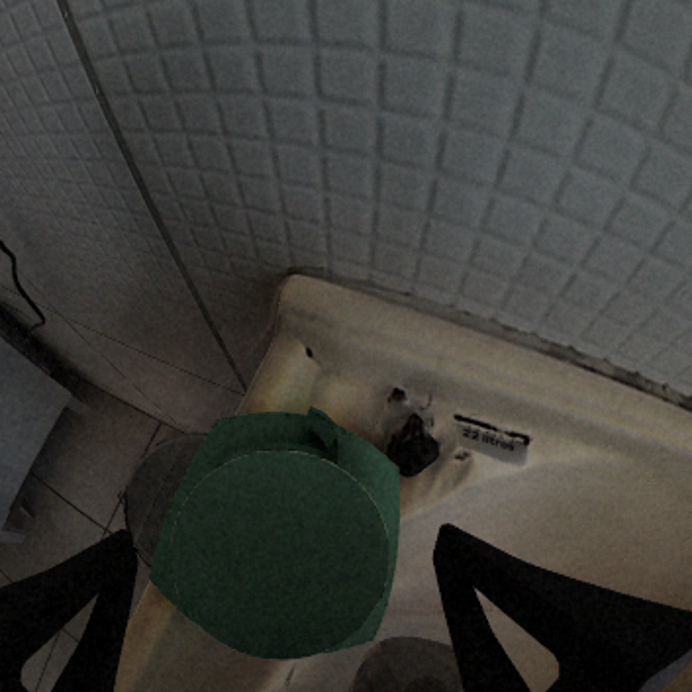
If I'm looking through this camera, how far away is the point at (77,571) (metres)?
Maybe 0.063 m.
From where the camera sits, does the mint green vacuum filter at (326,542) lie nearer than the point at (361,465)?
Yes.
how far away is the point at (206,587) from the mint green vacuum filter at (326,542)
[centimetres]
Approximately 2.7 cm.
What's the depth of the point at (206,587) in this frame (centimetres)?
I'd estimate 7.0 cm.
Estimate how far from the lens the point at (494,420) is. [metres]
The camera is 0.193 m from the point at (494,420).
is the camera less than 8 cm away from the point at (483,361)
No.
